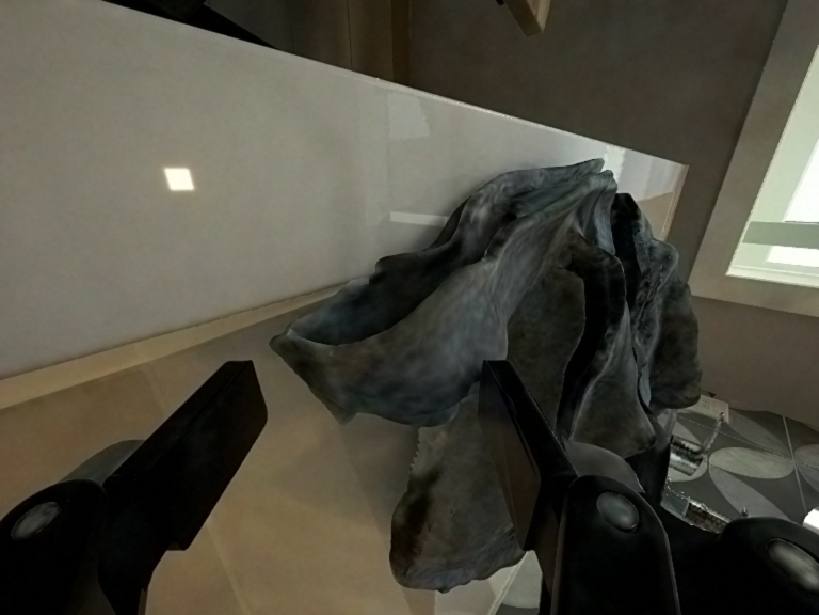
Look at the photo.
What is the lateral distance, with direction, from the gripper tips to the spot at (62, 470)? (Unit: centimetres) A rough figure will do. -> 15 to the left
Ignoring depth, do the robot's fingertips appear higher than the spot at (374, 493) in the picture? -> yes
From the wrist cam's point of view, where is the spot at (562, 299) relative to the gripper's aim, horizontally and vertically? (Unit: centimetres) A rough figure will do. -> 7 to the right / 1 up
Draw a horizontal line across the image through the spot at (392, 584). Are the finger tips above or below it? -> above
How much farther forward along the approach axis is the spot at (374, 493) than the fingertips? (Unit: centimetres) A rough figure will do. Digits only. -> 4
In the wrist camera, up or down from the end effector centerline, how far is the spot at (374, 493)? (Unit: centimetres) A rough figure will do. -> 11 down
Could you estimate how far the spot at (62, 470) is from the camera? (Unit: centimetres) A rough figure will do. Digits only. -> 14
